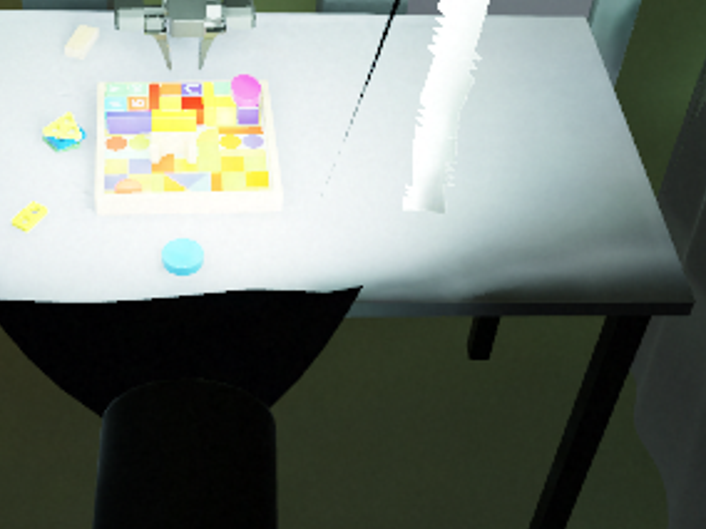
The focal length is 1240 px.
depth of the puzzle tray @ (234,175) (m)	1.6
depth of the spot at pixel (13,224) (m)	1.5
depth of the spot at pixel (500,103) (m)	1.8
depth of the spot at pixel (336,182) (m)	1.6
depth of the spot at pixel (453,234) (m)	1.6
